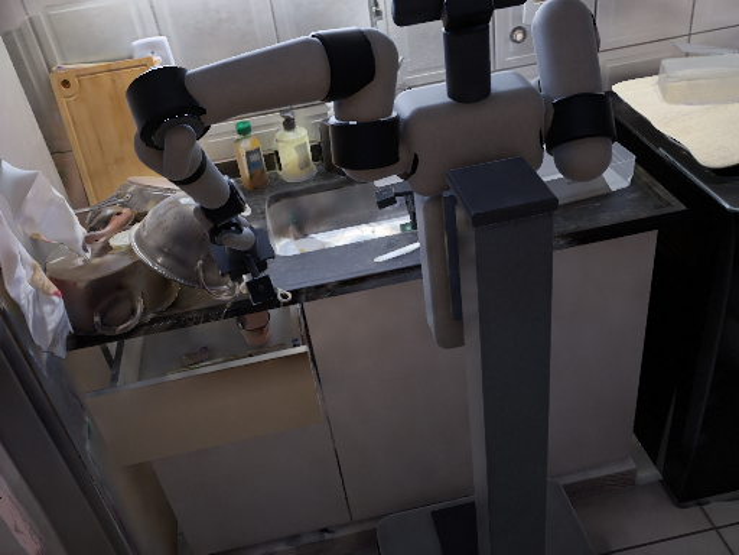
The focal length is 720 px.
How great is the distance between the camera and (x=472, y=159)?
98.5 cm

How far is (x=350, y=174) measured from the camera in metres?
0.978

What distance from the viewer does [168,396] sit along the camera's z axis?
1.324m

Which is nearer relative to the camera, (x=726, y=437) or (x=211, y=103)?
(x=211, y=103)

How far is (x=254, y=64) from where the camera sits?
85.5 cm

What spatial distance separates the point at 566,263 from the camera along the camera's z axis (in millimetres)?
1529

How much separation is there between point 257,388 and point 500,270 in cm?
61.1

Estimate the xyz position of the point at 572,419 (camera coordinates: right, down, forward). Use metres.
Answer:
(0.510, 0.357, 1.813)

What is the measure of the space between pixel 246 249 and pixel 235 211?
0.375ft

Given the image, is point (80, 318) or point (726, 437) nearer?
point (80, 318)

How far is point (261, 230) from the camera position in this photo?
4.285 ft

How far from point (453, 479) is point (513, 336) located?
982 mm

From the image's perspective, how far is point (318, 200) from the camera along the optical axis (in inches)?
69.08

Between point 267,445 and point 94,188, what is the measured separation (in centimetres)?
72.8

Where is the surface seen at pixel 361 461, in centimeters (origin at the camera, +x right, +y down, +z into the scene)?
(-1.9, 45.1, 176.7)

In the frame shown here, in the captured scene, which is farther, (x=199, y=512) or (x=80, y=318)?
(x=199, y=512)

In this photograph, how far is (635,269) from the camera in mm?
1571
